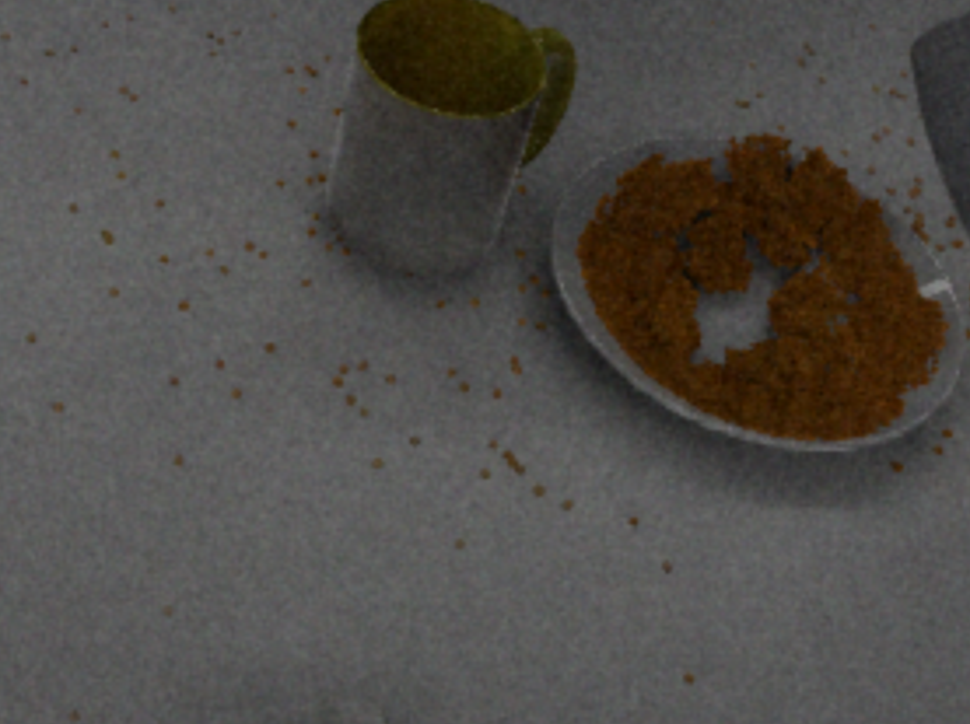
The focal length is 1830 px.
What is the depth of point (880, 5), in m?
1.014
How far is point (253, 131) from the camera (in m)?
0.855
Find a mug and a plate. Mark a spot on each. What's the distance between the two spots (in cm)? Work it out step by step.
Mug: at (421, 215), depth: about 77.3 cm
Plate: at (604, 176), depth: about 84.8 cm
Offset across the image: about 9.0 cm
Depth offset = 84.8 - 77.3 = 7.5 cm
Total distance = sqrt(offset across the image^2 + depth offset^2) = sqrt(9.0^2 + 7.5^2) = 11.7 cm
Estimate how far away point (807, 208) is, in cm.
85.8
